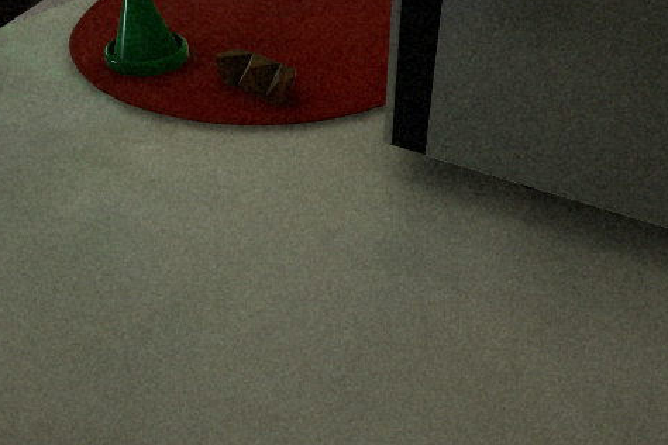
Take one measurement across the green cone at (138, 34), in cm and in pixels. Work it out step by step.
True size ≈ 6.0 cm
Edges: (105, 61), (161, 17)
Apparent size = √((161 − 105)² + (61 − 17)²) = 71 px
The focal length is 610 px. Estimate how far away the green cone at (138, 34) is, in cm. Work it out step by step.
Distance from the camera = focal length × true size / apparent size = 610 × 6.0 / 71 = 51.5 cm
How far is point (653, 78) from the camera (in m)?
0.316
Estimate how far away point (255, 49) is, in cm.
56.9
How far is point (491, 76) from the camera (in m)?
0.354
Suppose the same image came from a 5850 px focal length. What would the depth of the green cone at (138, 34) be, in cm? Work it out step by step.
Distance from the camera = focal length × true size / apparent size = 5850 × 6.0 / 71 = 494.4 cm
